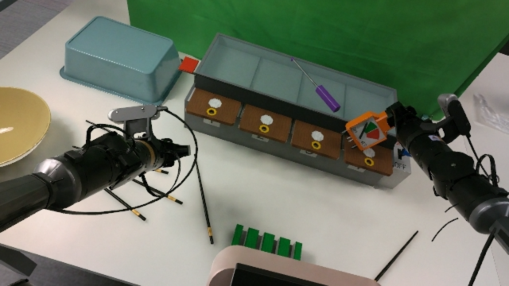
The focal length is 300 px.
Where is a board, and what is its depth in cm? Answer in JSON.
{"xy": [205, 102], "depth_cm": 73.8}
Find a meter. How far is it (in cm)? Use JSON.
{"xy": [363, 129], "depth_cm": 68.9}
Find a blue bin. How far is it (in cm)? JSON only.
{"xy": [102, 58], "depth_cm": 79.1}
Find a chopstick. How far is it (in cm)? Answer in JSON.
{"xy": [395, 257], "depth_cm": 72.1}
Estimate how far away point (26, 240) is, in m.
0.595
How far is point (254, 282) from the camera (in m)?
0.124
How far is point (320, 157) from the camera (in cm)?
79.4
